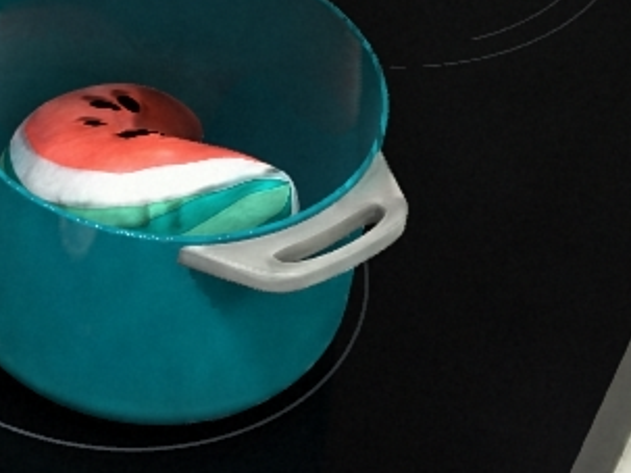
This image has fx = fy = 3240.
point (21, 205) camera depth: 807 millimeters
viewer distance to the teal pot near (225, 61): 901 millimeters
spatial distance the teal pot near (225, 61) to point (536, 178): 106 millimeters
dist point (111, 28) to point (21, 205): 101 millimeters
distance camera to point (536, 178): 949 millimeters
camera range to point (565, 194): 945 millimeters
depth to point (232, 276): 798 millimeters
